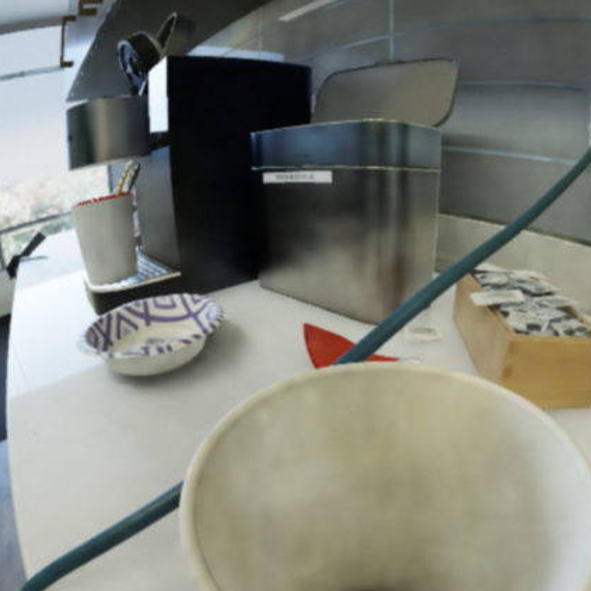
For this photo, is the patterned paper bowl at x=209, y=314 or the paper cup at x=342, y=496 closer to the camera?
the paper cup
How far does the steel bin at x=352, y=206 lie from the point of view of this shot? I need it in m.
0.387 meters
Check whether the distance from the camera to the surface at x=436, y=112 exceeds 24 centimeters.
yes
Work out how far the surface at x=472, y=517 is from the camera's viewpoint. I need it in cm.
9.9 centimeters
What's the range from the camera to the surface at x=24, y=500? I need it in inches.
7.6 inches
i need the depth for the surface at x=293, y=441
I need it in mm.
105 millimeters
